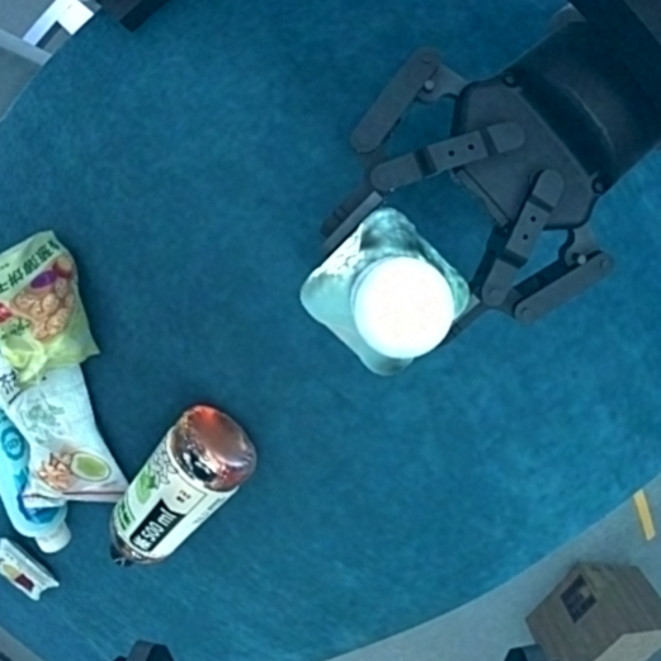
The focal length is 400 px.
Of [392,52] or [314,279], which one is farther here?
[392,52]

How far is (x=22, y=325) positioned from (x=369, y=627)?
0.454 m

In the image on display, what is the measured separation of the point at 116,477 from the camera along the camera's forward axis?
12.32 inches

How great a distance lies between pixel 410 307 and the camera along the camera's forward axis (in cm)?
12.2

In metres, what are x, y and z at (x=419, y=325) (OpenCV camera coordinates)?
(0.028, -0.002, 0.123)

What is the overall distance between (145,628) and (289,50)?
0.648 meters

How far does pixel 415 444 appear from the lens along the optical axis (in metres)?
0.306

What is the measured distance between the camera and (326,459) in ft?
1.021

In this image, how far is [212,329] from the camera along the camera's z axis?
291 mm

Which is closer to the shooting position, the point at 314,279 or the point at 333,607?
the point at 314,279

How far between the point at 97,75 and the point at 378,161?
0.271 m

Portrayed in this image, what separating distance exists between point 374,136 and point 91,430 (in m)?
0.311

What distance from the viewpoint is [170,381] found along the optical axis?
301mm

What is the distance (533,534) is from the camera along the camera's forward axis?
32.5 centimetres

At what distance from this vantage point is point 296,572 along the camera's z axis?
1.118 feet

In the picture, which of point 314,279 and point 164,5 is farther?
point 164,5

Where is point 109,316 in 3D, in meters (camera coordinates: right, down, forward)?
(-0.180, -0.016, 0.290)
